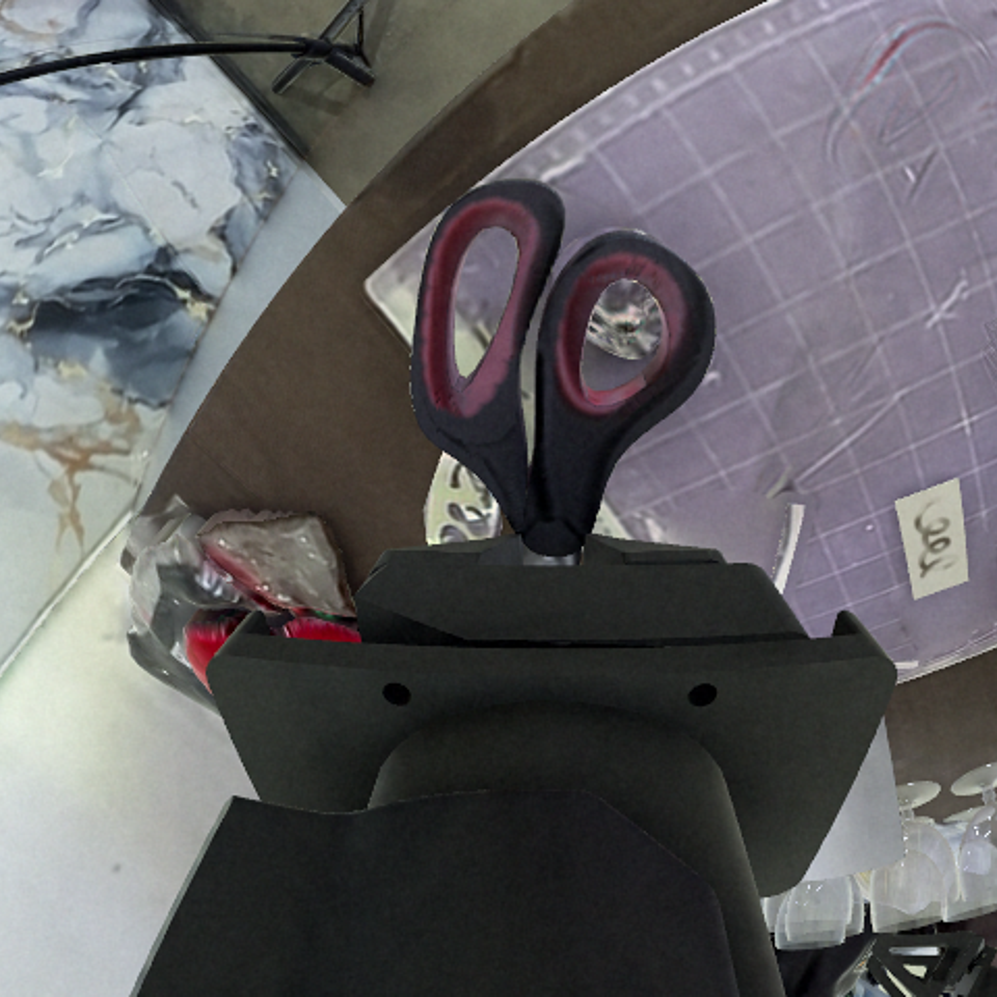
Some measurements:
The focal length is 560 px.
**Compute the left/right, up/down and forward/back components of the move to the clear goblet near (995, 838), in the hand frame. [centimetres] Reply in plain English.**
About 33.5 centimetres to the right, 26.1 centimetres down and 1.0 centimetres forward.

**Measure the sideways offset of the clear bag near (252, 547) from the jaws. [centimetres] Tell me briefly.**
I'd say 17.0 centimetres to the left.

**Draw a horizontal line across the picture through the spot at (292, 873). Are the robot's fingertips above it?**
Yes.

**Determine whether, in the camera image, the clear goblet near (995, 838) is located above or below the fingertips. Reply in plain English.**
The clear goblet near (995, 838) appears below the fingertips in the camera image.

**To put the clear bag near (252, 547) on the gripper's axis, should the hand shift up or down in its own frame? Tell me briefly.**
It's down.

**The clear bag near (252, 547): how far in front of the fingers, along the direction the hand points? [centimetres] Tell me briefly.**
9.7 centimetres forward.

